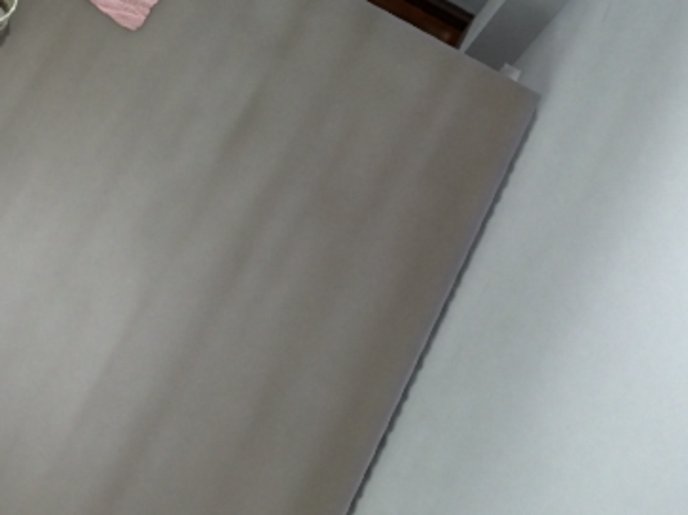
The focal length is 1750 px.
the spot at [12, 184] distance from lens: 237 cm
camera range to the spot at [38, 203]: 238 cm
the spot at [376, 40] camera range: 256 cm
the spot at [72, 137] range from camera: 241 cm
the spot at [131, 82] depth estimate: 245 cm
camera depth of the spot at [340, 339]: 242 cm
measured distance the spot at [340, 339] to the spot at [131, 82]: 47 cm
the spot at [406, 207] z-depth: 250 cm
